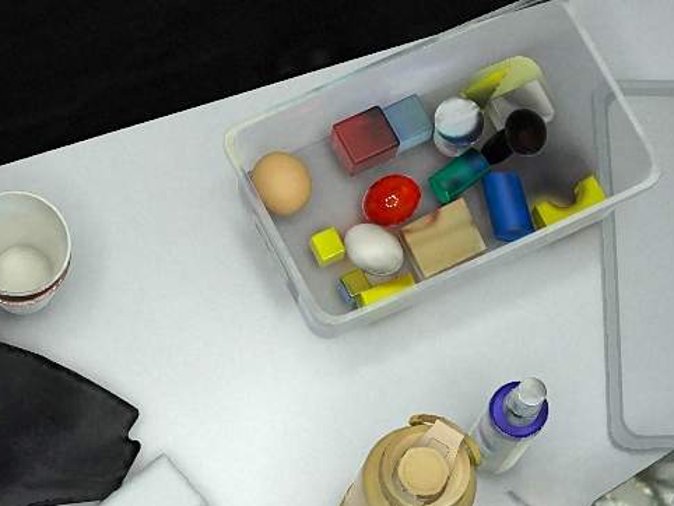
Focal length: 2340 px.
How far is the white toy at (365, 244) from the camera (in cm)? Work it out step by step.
Actual size ≈ 5.6 cm
Edge pixels: (348, 231), (399, 268)
Apparent size = √((399 - 348)² + (268 - 231)²) = 63 px
Depth = focal length · actual size / apparent size = 2340 · 5.6 / 63 = 208.0 cm
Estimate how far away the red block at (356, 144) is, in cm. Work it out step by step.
Actual size ≈ 5.5 cm
Edge pixels: (337, 154), (391, 127)
Apparent size = √((391 - 337)² + (154 - 127)²) = 60 px
Depth = focal length · actual size / apparent size = 2340 · 5.5 / 60 = 214.5 cm
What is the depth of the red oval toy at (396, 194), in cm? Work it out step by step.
Actual size ≈ 5.3 cm
Edge pixels: (370, 221), (413, 178)
Apparent size = √((413 - 370)² + (221 - 178)²) = 61 px
Depth = focal length · actual size / apparent size = 2340 · 5.3 / 61 = 203.3 cm
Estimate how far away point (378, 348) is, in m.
2.063
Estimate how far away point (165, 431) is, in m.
2.031
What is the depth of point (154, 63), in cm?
294.9
